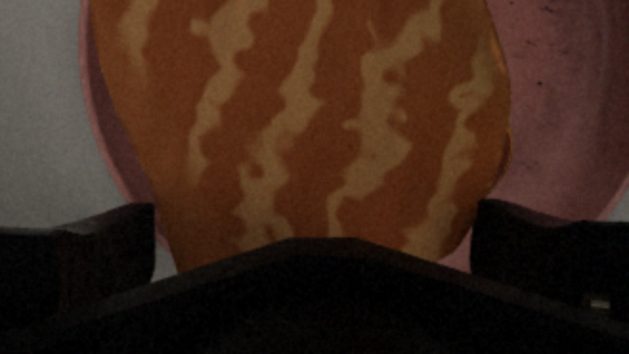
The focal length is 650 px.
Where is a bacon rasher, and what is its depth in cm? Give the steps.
Location: (369, 35)
Opposite edges: (109, 94), (489, 6)
Apparent size = √((489 - 109)² + (94 - 6)²) = 390 px
True size ≈ 10.6 cm
Distance = focal length × true size / apparent size = 650 × 10.6 / 390 = 17.7 cm
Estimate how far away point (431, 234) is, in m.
0.19
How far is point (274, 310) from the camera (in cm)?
9.1
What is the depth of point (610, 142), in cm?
25.2
